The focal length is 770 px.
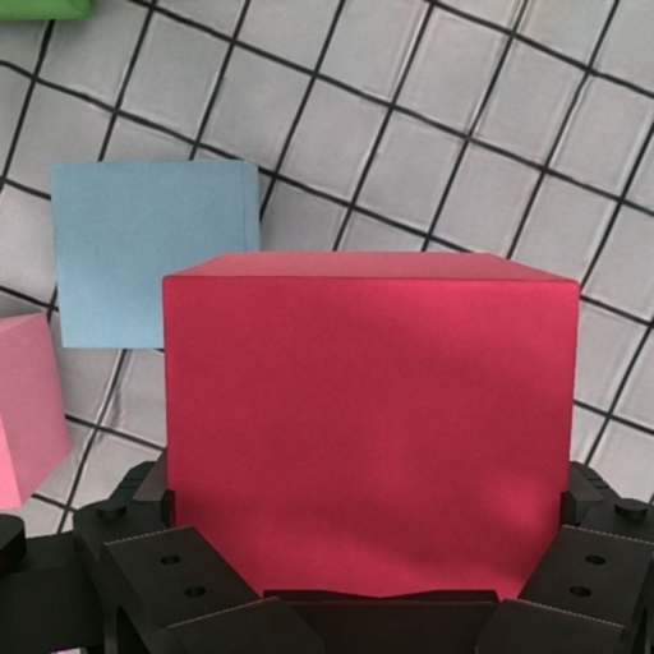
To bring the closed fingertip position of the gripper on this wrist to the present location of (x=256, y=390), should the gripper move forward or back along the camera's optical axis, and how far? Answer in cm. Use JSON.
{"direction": "back", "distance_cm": 3.7}

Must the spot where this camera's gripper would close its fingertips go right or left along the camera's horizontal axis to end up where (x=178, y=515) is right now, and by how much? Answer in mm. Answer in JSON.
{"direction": "left", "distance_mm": 33}

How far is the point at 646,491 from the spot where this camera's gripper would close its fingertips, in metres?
0.266

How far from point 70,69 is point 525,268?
0.872 feet

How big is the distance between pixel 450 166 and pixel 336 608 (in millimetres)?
282

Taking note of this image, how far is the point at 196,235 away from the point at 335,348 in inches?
6.62

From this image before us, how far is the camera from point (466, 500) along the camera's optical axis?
13.5 cm

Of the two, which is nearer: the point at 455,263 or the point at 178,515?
the point at 178,515

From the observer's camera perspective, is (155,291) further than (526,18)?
No

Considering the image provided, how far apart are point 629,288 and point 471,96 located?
117mm

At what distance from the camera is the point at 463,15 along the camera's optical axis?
338 mm

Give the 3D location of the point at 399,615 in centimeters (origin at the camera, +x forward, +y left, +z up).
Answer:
(9.5, -0.9, -3.6)

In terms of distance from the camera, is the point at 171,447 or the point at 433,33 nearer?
the point at 171,447

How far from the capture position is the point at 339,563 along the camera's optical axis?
0.449ft

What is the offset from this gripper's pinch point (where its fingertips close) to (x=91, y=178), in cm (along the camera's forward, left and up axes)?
(11.4, 9.4, 8.9)

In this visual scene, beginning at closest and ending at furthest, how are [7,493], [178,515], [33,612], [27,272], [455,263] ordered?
[33,612], [178,515], [455,263], [7,493], [27,272]

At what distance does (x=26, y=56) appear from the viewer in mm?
342

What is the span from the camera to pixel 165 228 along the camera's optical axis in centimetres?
28.6

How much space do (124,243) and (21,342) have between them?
79 millimetres

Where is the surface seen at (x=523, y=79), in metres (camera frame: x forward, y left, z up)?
(0.344, -0.088, 0.111)

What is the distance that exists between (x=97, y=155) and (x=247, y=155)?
0.068 meters

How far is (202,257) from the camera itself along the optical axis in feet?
0.947

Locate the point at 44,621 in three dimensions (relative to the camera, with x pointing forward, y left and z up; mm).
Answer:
(116, 43, -45)

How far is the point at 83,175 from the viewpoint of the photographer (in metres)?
0.283

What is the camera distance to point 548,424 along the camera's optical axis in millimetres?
132

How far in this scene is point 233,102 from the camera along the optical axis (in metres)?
0.346

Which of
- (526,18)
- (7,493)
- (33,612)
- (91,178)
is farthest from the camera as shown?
(526,18)
